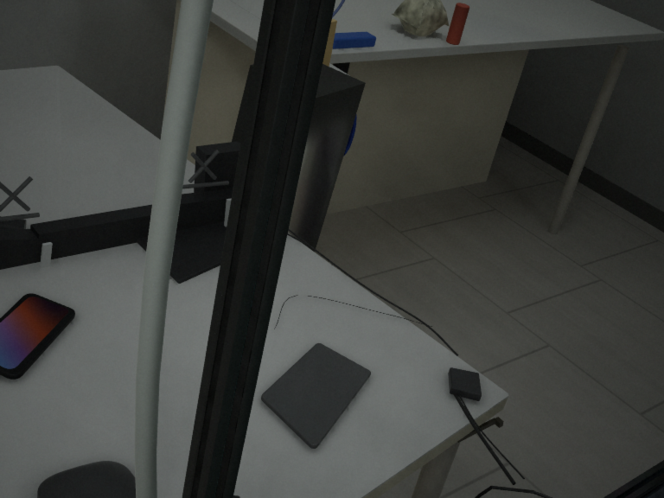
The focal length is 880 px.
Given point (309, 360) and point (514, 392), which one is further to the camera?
point (514, 392)

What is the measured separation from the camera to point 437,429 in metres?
1.085

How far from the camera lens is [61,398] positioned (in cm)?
99.9

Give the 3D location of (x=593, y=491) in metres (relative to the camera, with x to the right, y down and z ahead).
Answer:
(0.625, 0.580, 2.114)

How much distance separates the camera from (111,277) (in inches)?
47.93

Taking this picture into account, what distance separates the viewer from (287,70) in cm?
34.2

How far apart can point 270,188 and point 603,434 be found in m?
2.133

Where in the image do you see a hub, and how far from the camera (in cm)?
[471, 388], 114.7 cm

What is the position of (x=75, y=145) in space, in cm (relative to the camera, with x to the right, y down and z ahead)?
(-44.2, -17.8, 152.5)

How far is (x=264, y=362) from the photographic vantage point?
1127 millimetres

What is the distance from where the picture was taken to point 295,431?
40.33 inches

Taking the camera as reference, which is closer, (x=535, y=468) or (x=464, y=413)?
(x=464, y=413)

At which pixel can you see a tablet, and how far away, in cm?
(324, 387), 109.6 cm

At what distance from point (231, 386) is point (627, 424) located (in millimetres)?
2153

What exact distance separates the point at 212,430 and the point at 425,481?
0.852 meters

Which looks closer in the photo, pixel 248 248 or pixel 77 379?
pixel 248 248

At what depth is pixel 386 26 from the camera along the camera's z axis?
2293 mm

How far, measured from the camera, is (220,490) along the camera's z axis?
1.553 feet

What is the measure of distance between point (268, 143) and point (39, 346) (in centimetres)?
78.3

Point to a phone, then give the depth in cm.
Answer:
[34,329], 107.6 cm
